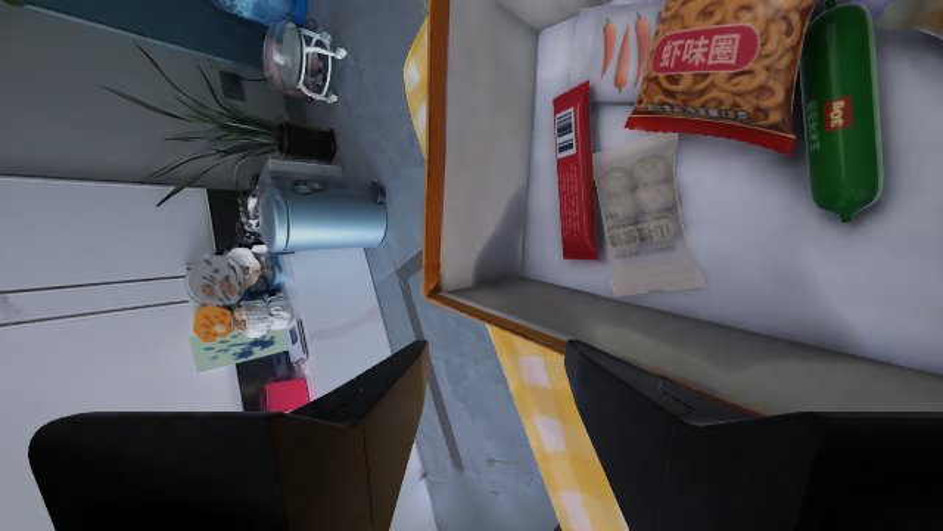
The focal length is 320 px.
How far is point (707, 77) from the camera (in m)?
0.140
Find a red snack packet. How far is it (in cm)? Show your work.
Location: (575, 151)
Opposite edges: (570, 90), (579, 259)
Apparent size = √((579 − 570)² + (259 − 90)²) = 169 px
Physical size ≈ 12.1 cm
Distance = focal length × physical size ÷ apparent size = 320 × 12.1 ÷ 169 = 22.9 cm
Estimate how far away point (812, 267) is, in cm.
16.0
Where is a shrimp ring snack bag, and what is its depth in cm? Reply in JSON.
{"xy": [702, 84], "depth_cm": 14.3}
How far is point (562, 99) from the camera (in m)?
0.234
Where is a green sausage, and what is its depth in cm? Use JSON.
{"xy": [849, 105], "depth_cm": 13.2}
